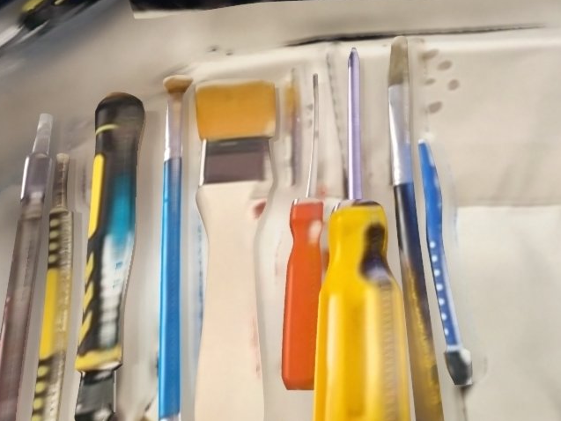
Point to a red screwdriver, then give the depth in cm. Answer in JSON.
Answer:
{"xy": [297, 331], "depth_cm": 12.7}

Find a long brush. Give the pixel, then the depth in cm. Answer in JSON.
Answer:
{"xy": [431, 415], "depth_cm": 11.4}

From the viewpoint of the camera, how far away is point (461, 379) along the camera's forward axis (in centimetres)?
11.9

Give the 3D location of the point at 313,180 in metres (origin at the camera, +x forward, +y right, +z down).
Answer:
(0.153, 0.014, -0.011)

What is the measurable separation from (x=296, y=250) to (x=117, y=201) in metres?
0.066

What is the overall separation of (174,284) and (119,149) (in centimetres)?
5.6

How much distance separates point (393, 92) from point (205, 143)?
0.265ft

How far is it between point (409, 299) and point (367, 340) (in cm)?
2.8

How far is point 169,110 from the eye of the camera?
0.177 meters

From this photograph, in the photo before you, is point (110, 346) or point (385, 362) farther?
point (110, 346)

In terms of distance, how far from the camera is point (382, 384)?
0.344ft

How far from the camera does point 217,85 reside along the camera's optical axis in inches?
6.97

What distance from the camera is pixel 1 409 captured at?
13.7cm

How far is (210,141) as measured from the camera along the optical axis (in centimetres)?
16.7

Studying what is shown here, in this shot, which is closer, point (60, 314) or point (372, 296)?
point (372, 296)

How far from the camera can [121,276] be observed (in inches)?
5.74

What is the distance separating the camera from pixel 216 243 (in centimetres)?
14.8

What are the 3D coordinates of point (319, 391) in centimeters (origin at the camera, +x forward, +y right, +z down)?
(11.2, 1.1, 5.2)

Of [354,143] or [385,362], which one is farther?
[354,143]
